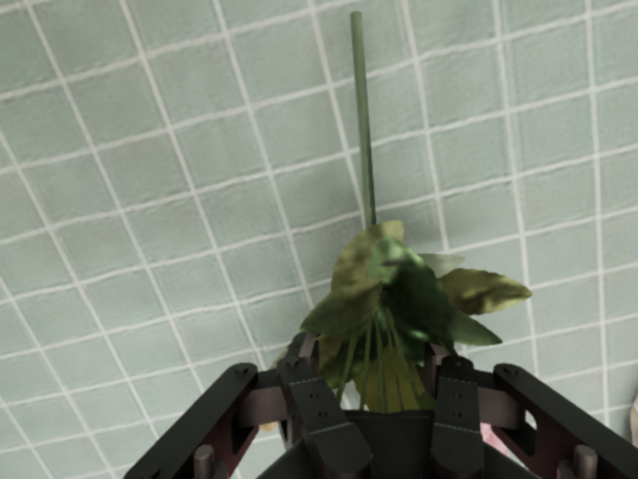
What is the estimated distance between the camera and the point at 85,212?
0.231m

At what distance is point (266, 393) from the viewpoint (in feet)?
0.449

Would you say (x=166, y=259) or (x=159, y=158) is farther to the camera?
(x=166, y=259)

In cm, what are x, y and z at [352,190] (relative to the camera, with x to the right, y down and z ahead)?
(2.2, -3.1, 21.8)

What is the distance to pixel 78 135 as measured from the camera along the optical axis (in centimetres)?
21.4

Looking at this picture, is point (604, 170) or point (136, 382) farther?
point (136, 382)

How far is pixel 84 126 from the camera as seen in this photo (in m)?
0.212

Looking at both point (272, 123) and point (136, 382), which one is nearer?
point (272, 123)

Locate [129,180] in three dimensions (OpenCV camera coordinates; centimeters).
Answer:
(-11.5, -3.7, 22.2)

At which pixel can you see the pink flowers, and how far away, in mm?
(389, 324), 164 mm

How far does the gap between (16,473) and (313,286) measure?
290mm

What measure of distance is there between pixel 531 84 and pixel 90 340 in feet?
1.085

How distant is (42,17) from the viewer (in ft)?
0.632

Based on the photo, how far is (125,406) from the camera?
284mm

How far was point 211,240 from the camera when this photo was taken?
23.4 centimetres

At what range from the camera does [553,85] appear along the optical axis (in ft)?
0.625

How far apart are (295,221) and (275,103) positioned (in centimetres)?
7.2

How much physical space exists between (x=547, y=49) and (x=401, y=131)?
0.091 meters
